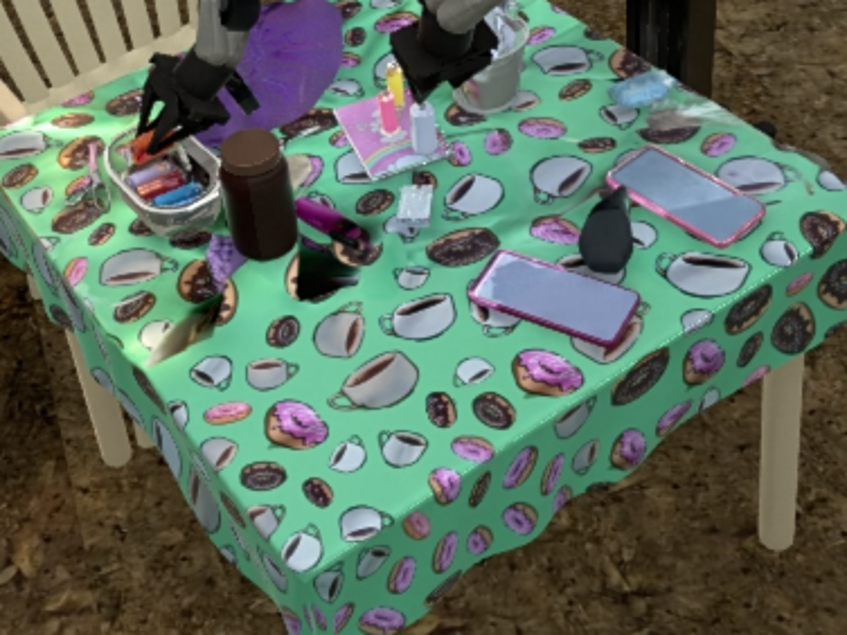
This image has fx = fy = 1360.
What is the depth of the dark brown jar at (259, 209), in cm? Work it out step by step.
Real size ≈ 7.7 cm
Endpoints: (225, 215), (294, 204)
Size in the image = √((294 − 225)² + (215 − 204)²) = 70 px
Distance from the camera = focal length × real size / size in the image = 1360 × 7.7 / 70 = 149.6 cm
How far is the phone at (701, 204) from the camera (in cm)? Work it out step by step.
Real size ≈ 16.5 cm
Endpoints: (621, 162), (747, 229)
Size in the image = √((747 − 621)² + (229 − 162)²) = 143 px
Distance from the camera = focal length × real size / size in the image = 1360 × 16.5 / 143 = 156.9 cm
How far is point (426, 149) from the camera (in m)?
1.613
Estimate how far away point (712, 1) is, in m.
2.042
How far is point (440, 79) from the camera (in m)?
1.429
